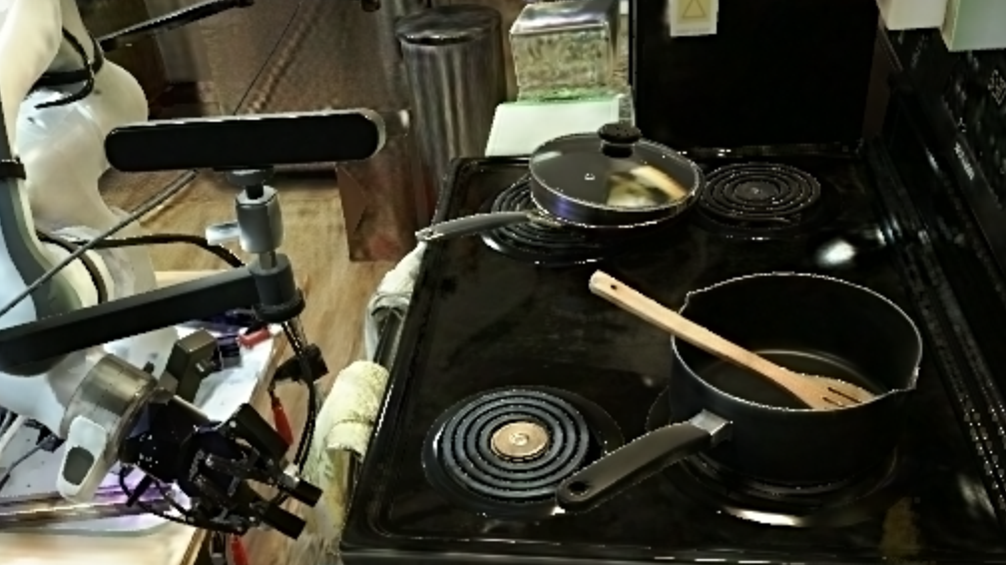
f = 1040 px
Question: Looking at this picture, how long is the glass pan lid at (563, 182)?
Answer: Looks like 0.20 m.

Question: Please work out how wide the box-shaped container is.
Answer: It's about 0.20 m across.

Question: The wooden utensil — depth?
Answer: Approximately 0.94 m.

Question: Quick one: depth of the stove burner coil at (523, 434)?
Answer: About 1.01 m from the camera.

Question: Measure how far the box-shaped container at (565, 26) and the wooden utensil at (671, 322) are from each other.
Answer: Roughly 0.96 m in a straight line.

